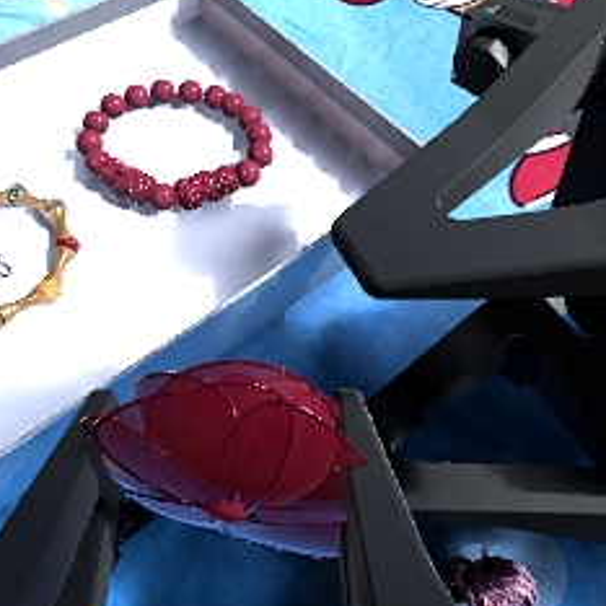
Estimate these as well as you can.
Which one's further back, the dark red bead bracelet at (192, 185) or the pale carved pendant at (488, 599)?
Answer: The dark red bead bracelet.
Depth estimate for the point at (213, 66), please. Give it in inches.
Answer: 13 in.
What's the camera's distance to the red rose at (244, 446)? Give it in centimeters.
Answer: 10 cm.
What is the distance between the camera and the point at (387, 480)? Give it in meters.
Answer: 0.10 m.
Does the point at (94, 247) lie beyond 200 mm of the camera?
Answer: Yep.
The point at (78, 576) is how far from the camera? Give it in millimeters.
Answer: 110 mm.
